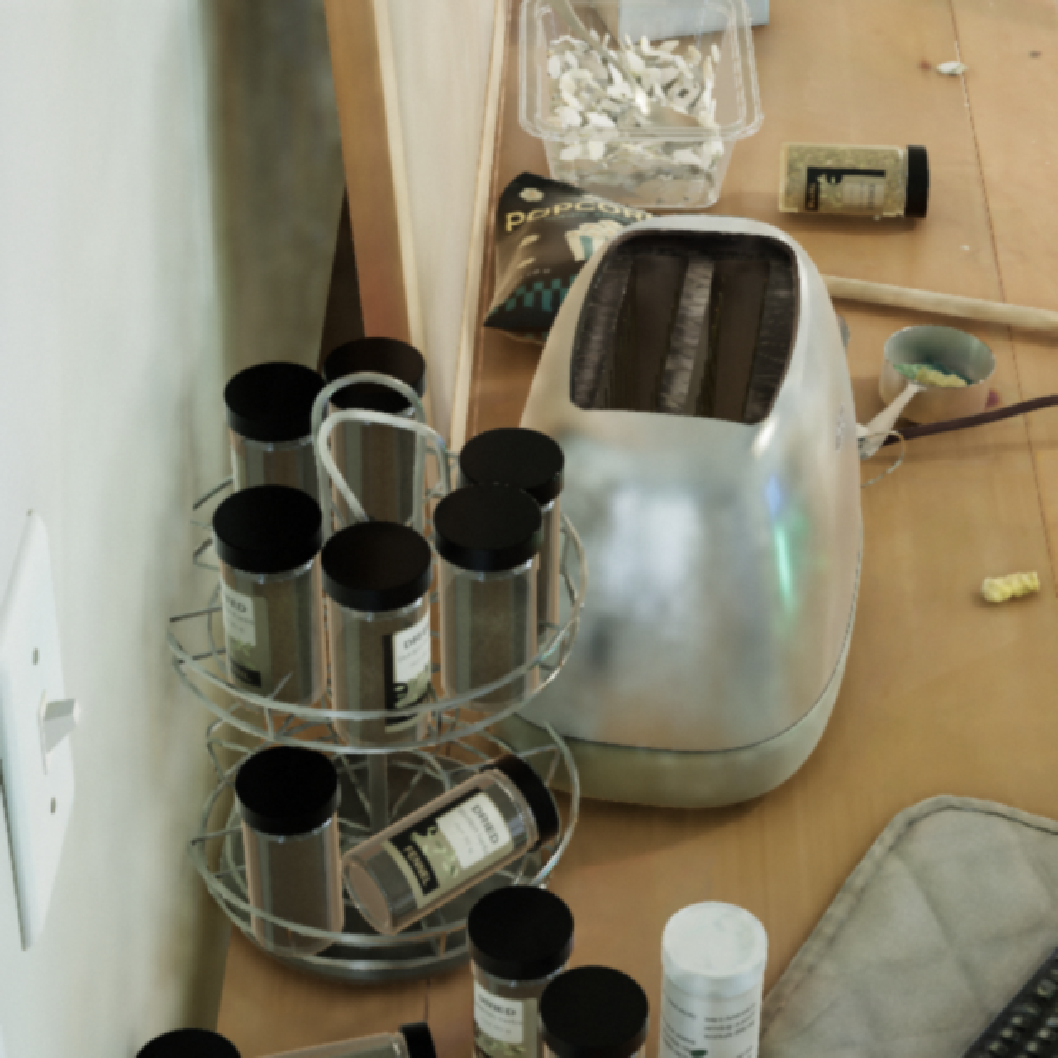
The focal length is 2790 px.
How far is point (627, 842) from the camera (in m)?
1.280
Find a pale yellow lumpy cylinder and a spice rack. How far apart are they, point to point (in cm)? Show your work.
Pale yellow lumpy cylinder: pixel (1012, 587), depth ≈ 141.4 cm
Spice rack: pixel (404, 791), depth ≈ 128.5 cm
Gap across the image ≈ 31.6 cm
Depth gap = 141.4 - 128.5 = 12.9 cm
Total distance = sqrt(gap across the image^2 + depth gap^2) = sqrt(31.6^2 + 12.9^2) = 34.1 cm
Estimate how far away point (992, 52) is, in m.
1.867
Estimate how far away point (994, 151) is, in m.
1.765
